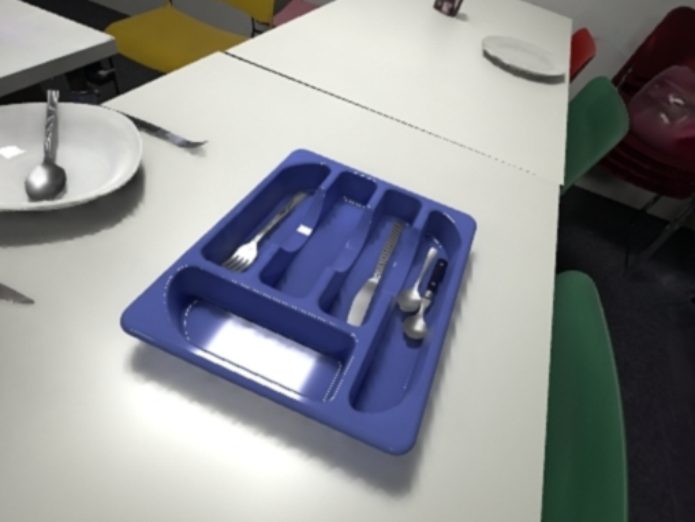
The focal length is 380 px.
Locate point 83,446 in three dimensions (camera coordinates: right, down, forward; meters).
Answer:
(-0.211, 0.149, 0.315)

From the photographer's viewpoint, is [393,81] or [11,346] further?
[393,81]

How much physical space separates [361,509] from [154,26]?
181.0 cm

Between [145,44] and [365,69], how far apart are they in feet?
3.28

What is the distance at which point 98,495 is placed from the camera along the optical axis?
0.966 feet

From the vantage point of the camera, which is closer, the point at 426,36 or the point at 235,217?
the point at 235,217

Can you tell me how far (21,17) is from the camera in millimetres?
741

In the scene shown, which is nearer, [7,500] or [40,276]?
[7,500]

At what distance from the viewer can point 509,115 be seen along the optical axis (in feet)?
2.89

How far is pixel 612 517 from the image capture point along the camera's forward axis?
1.023ft

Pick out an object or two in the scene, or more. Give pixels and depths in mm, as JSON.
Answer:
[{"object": "blue cutlery tray", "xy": [283, 349], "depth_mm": 396}, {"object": "spoon", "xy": [418, 324], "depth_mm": 438}, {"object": "white plate", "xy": [519, 52], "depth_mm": 1181}, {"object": "knife", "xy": [362, 304], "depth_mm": 444}]

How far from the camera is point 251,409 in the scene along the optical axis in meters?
0.35

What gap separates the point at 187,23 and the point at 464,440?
73.12 inches

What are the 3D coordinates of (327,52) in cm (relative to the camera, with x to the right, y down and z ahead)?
(-4.5, -48.9, 93.0)

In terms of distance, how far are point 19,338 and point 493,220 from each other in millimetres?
598

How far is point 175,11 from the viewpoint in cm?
167.4

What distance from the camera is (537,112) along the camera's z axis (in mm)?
919

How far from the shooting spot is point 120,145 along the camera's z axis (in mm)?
540
